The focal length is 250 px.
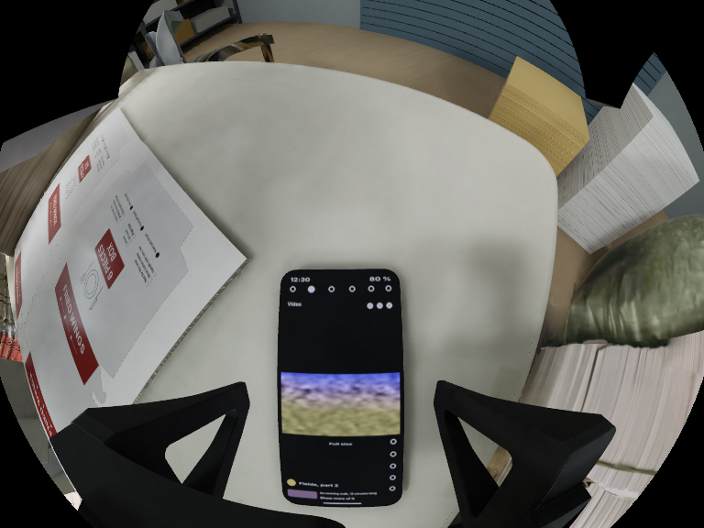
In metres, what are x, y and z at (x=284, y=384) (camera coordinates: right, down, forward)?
(-0.041, 0.073, 0.140)

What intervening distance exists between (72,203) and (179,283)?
294 millimetres

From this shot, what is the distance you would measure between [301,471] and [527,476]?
5.44 inches

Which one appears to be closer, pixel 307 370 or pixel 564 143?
pixel 307 370

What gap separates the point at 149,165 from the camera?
20.8 cm

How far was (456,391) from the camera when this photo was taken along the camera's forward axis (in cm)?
8.0

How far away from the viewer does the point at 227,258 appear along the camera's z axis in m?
0.17

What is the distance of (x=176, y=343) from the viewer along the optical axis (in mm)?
150

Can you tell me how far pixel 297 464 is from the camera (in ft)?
0.40

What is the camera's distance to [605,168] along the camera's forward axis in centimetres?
60.1

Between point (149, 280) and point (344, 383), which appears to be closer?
point (344, 383)

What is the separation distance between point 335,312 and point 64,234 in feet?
1.28

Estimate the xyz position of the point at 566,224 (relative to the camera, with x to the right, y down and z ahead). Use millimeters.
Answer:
(1092, -203, 959)

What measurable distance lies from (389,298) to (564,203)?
1.28 metres

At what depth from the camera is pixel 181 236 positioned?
17.7 cm

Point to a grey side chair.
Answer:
(169, 55)

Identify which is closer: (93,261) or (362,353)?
(362,353)

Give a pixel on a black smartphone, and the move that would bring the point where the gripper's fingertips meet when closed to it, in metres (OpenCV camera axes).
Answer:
[325, 443], offset (-0.010, 0.048, 0.024)

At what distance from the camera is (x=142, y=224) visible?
0.18 meters
